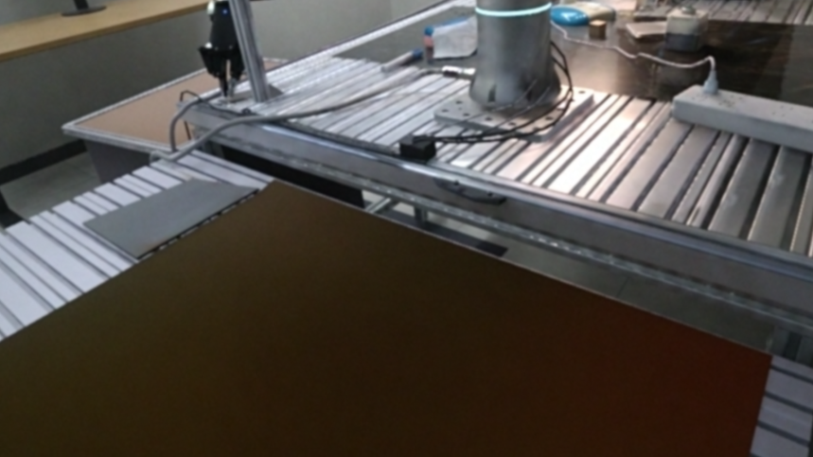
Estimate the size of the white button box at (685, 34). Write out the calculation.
Real size ≈ 9.4 cm
Opposite edges: (684, 51), (688, 6)
Size in pixels = √((688 − 684)² + (51 − 6)²) = 45 px
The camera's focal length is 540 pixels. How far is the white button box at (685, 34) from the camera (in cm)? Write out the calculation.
Distance from the camera = focal length × real size ÷ size in pixels = 540 × 9.4 ÷ 45 = 112.8 cm
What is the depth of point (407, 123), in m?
0.99
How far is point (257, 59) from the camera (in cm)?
113.2
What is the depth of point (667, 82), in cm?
103.9
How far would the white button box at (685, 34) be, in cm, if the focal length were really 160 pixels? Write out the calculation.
Distance from the camera = focal length × real size ÷ size in pixels = 160 × 9.4 ÷ 45 = 33.4 cm
